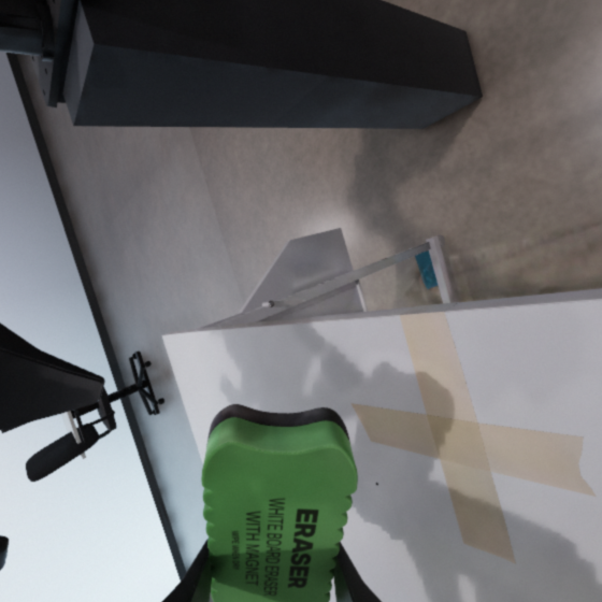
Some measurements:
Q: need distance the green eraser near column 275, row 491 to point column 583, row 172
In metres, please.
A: 0.844 metres
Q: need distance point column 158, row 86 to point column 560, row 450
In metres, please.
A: 0.445 metres
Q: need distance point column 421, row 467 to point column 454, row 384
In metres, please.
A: 0.061 metres
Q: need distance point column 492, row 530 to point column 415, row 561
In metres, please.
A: 0.073 metres
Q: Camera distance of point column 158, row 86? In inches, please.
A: 14.5 inches
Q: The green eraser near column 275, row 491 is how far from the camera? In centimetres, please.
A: 12.9 centimetres
